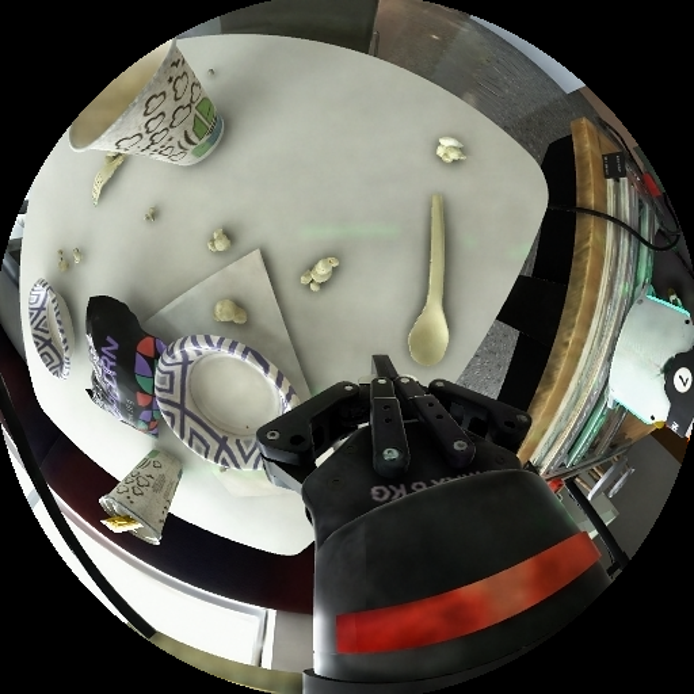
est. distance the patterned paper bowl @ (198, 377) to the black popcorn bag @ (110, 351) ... 96mm
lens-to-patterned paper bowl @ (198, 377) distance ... 215mm
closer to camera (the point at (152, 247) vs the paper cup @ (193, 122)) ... the paper cup @ (193, 122)
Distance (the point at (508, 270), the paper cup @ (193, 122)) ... 288mm
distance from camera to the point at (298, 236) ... 176mm
